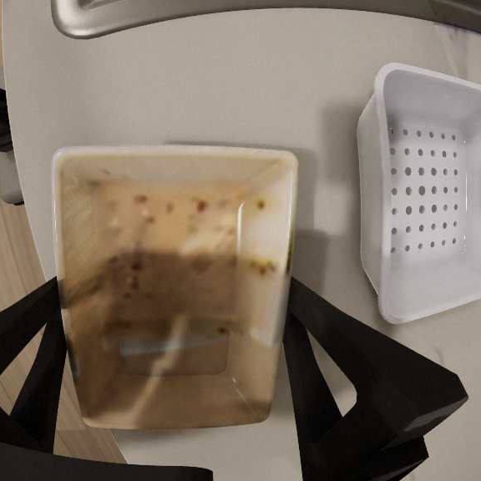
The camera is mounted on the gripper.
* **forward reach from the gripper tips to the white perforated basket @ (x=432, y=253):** 1.5 inches
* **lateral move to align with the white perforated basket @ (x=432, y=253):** 6.6 inches right
